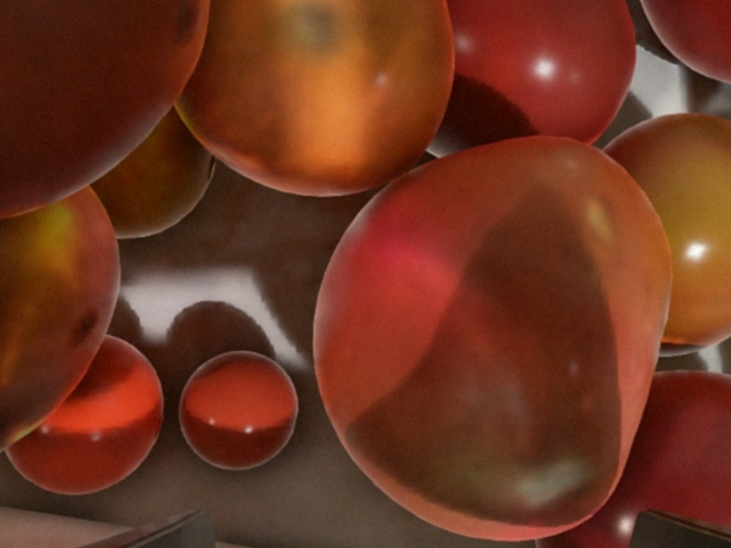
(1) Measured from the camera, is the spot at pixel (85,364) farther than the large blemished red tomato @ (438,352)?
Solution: yes
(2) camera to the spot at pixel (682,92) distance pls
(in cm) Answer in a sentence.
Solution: Relative to the camera, the spot at pixel (682,92) sits at a depth of 23.6cm.
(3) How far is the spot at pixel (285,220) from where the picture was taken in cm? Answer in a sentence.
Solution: The photo places the spot at pixel (285,220) at a depth of 21.2cm.
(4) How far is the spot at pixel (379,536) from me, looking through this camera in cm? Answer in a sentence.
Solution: From where the picture was taken, the spot at pixel (379,536) is about 19.6cm away.
